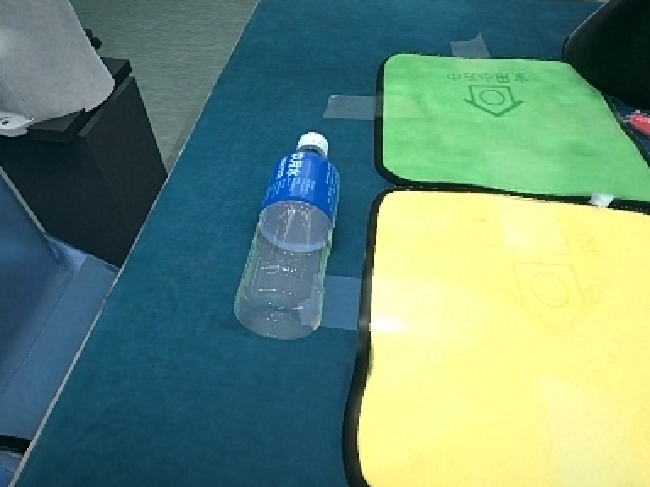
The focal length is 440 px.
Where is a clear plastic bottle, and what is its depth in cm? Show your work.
Location: (307, 215)
Edge pixels: (252, 238), (329, 249)
Size in the image = sqrt((329 - 252)**2 + (249 - 238)**2) = 78 px
Actual size ~ 6.0 cm
Distance = focal length * actual size / size in the image = 440 * 6.0 / 78 = 33.8 cm
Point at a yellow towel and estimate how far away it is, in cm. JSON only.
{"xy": [461, 339], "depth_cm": 32.7}
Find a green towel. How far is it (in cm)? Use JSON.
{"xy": [440, 132], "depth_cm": 50.3}
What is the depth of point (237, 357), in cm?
32.3
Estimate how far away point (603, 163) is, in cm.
46.5
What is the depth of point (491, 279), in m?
0.36
